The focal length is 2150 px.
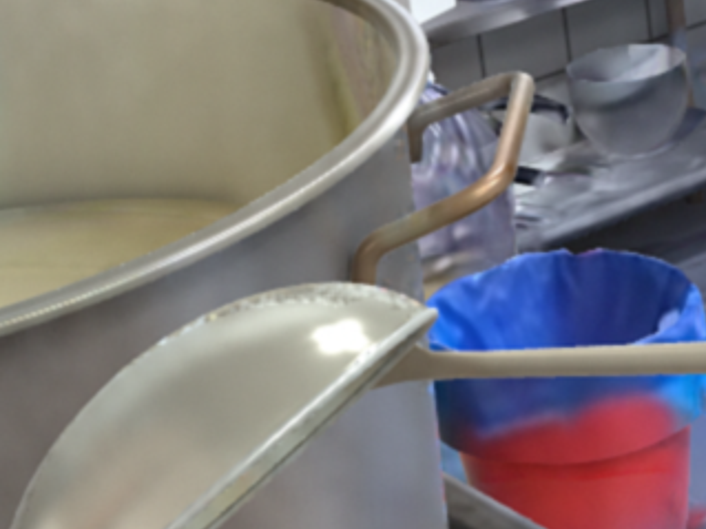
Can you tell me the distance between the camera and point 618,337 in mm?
2411

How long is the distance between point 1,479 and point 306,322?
0.18 meters

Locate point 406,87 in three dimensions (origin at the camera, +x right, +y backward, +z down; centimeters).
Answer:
(1.6, -63.5, -5.2)

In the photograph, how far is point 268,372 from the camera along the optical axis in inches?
15.17

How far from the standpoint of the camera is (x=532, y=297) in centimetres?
242.1

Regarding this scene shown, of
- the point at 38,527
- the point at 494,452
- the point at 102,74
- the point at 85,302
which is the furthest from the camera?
the point at 494,452

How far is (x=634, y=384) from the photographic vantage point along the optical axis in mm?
2168

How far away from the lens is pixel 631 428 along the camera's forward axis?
2182mm

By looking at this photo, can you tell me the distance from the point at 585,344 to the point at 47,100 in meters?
1.63

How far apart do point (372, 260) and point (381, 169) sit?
1.38 inches

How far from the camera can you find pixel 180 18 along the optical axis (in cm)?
81.6

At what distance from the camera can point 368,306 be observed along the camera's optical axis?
40.5cm

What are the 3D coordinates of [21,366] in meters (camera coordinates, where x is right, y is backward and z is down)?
(-0.082, -0.541, 0.025)

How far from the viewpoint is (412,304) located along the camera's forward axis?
1.368 ft

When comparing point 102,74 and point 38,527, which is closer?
point 38,527

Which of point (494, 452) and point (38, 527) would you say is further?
point (494, 452)

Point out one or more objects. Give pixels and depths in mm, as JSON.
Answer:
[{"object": "large steel ladle", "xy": [122, 459], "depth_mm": 384}]

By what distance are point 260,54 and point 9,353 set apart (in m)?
0.28
